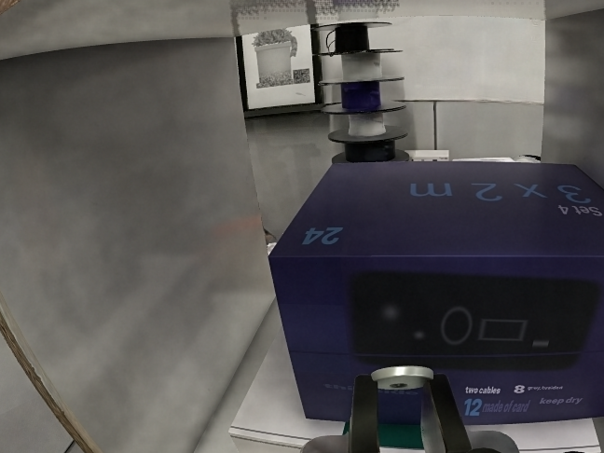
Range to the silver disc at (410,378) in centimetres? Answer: roughly 10.4 centimetres
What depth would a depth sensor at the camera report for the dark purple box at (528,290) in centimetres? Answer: roughly 14.2 centimetres
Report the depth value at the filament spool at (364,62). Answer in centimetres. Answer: roughly 85.2 centimetres
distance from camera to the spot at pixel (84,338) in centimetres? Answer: roughly 19.0 centimetres
